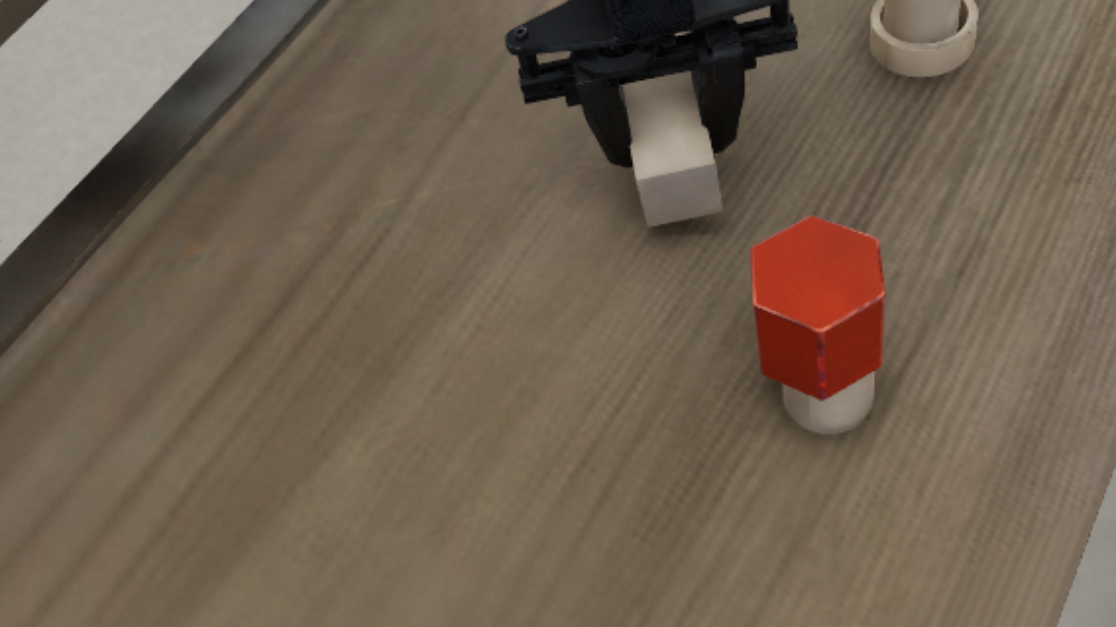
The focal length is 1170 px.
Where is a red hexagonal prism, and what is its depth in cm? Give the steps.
Location: (843, 303)
Edges: (814, 216), (825, 399)
Size in pixels = sqrt((825 - 814)^2 + (399 - 216)^2) = 183 px
Actual size: about 5.8 cm
Distance = focal length * actual size / size in pixels = 1170 * 5.8 / 183 = 37.1 cm
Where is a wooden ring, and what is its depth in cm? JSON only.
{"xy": [889, 52], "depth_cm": 48.8}
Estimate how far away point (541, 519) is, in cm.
40.8
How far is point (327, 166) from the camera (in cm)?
53.3
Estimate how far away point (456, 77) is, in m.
0.549
